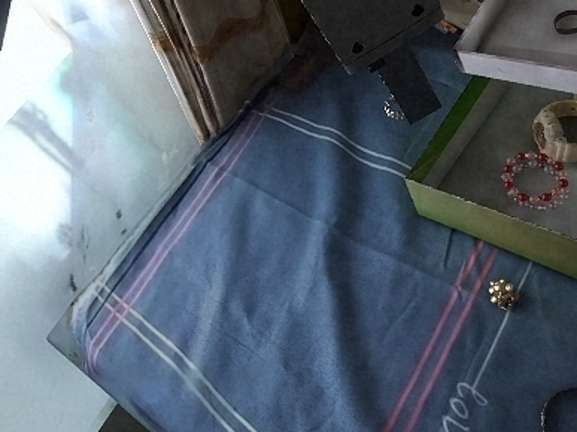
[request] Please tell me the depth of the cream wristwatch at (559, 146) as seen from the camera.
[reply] 0.577 meters.
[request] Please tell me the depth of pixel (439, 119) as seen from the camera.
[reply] 0.686 meters.
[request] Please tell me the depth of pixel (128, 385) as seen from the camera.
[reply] 0.639 meters.
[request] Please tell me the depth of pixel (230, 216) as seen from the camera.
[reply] 0.711 meters.
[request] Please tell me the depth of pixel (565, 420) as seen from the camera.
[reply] 0.494 meters.
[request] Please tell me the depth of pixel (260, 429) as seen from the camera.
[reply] 0.568 meters.
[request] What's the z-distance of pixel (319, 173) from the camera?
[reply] 0.699 meters.
